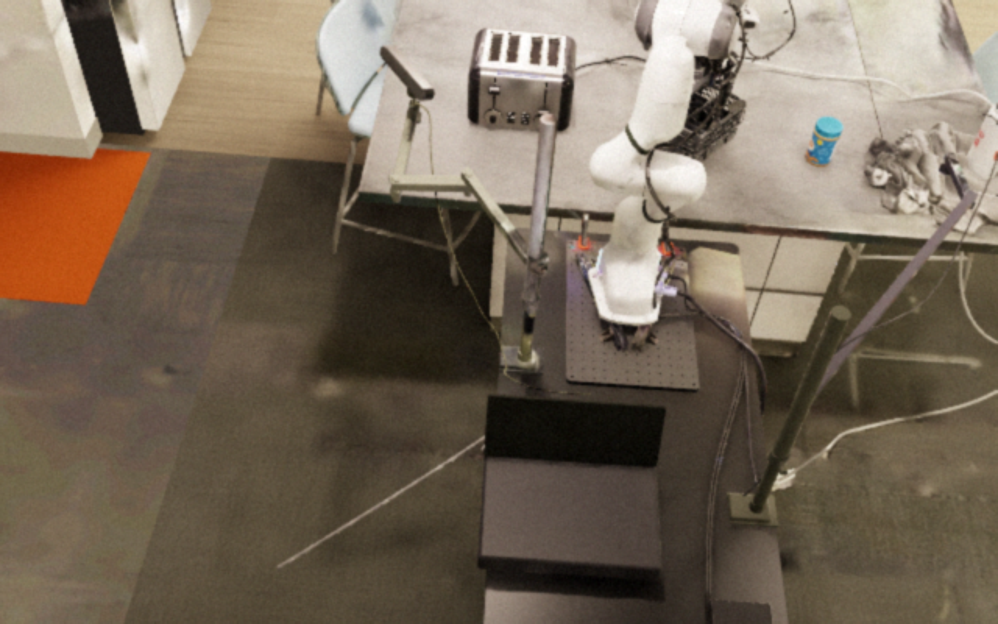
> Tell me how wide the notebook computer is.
I'd estimate 0.36 m.
